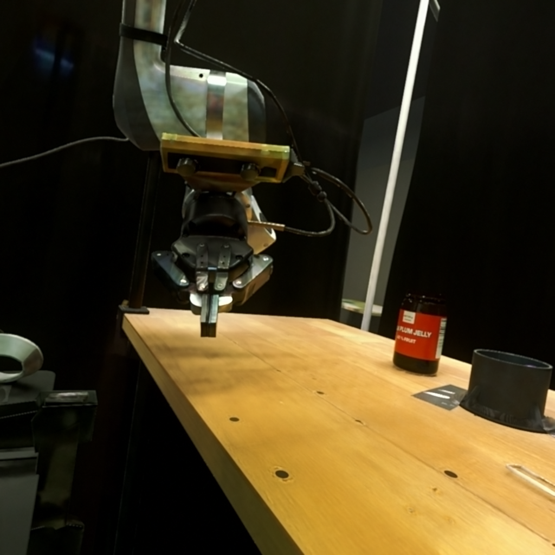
**Depth of the black holder at (515, 384) from the viewer?
a) 0.389 m
b) 0.041 m
c) 0.087 m
d) 0.184 m**
a

**For this image, is the oval ring at (7, 342) less than 0.21 m away from the camera?
a) Yes
b) No**
b

**Of pixel (420, 420) and pixel (427, 494), which lies nearer to the camera?
a) pixel (427, 494)
b) pixel (420, 420)**
a

**Which of pixel (320, 317) and the dark jar at (413, 344) is at the greater distance from the camera?
a) pixel (320, 317)
b) the dark jar at (413, 344)**
a

**what is distance of pixel (443, 475) to the camera
a) 1.226 m
b) 0.120 m
c) 0.564 m
d) 0.260 m**
d

**Which sits closer to the camera, pixel (302, 38) or pixel (356, 430), in this frame?
a) pixel (302, 38)
b) pixel (356, 430)**
b

**How much distance separates the camera from pixel (272, 277)?
a) 4.476 m
b) 2.132 m
c) 1.016 m**
c

**how far the dark jar at (413, 344) from the oval ring at (7, 342)
a) 1.091 m
b) 0.514 m**
b

